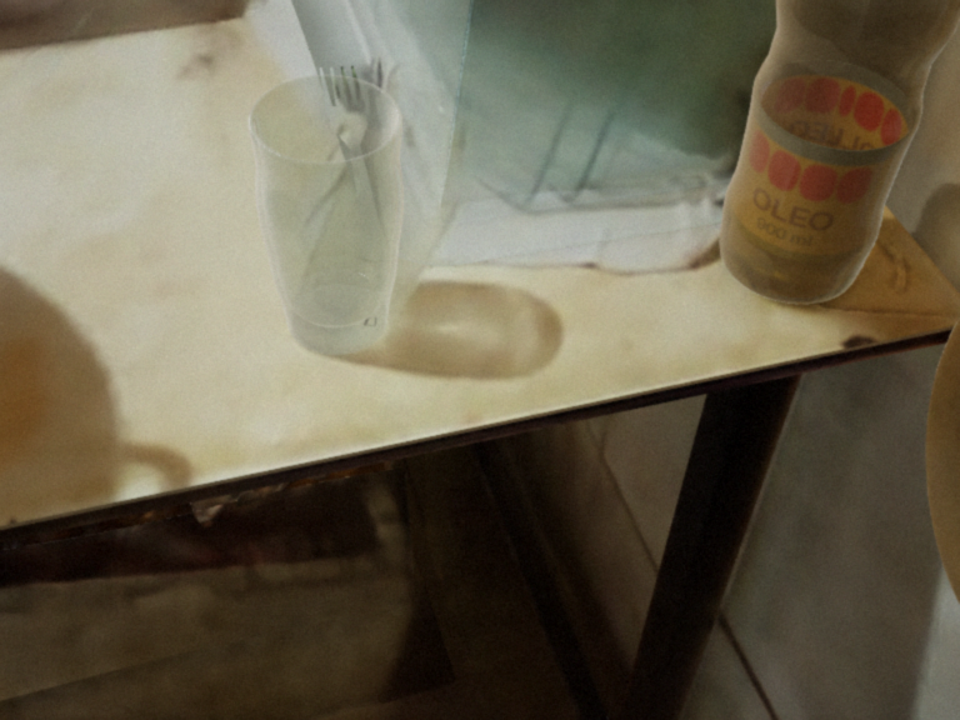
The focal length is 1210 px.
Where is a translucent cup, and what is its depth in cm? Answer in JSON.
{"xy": [345, 226], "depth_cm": 53.0}
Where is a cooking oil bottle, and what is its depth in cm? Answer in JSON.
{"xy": [879, 53], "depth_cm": 52.1}
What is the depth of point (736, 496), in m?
0.897
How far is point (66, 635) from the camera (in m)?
1.228
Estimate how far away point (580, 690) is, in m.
1.339
